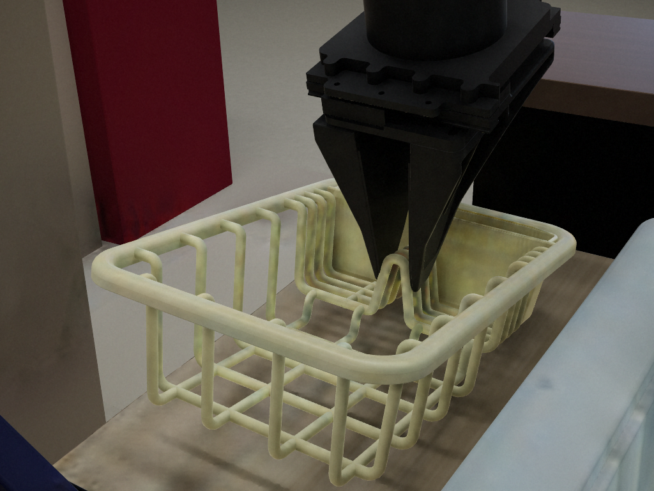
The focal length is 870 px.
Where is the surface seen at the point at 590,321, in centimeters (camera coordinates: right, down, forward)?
(8.1, 2.3, 26.5)

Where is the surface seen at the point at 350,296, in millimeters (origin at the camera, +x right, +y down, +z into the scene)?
(11, 24, 406)

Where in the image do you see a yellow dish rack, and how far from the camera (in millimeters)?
(482, 301), 305 millimeters

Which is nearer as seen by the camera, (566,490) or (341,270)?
(566,490)

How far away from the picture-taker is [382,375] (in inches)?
9.99

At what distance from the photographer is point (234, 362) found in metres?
0.36

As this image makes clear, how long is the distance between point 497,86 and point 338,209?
0.14m

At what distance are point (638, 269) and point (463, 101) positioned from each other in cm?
8.6

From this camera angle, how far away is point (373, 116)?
0.34m

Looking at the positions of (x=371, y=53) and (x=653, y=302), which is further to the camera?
(x=371, y=53)

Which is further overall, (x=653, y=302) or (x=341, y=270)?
(x=341, y=270)

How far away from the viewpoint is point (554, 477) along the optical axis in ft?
0.68

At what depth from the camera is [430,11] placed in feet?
1.05

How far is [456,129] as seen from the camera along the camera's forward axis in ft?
1.08

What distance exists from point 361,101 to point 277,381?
114mm

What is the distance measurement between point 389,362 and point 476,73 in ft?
0.41

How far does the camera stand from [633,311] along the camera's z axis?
0.27 m

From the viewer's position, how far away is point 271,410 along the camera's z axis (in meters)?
0.29
